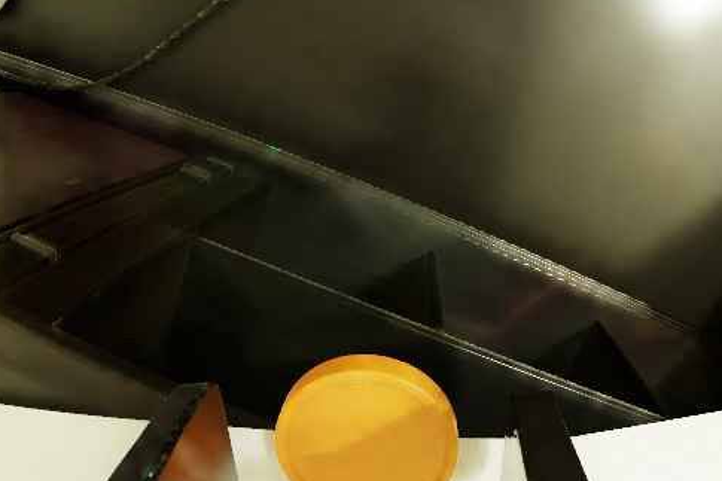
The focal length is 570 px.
[INFO] the surface at (596, 450) in-plane TCP correction (centimetres; positive means right and down): +4, +1
